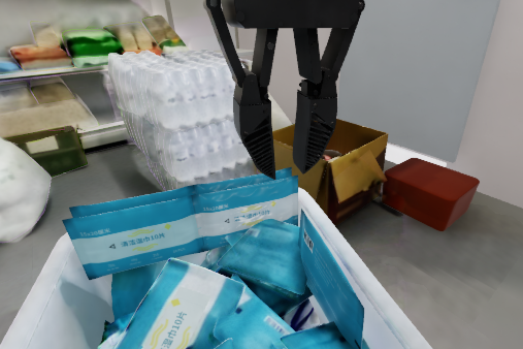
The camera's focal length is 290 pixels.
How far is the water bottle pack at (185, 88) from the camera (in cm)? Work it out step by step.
Physical span ≈ 23.9 cm
Endpoints: (183, 64), (190, 126)
Apparent span = √((190 - 183)² + (126 - 64)²) = 62 px
Distance = focal length × physical span / apparent span = 290 × 23.9 / 62 = 111.8 cm
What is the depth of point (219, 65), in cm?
113.2
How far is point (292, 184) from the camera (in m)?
0.375
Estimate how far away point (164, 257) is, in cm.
35.2
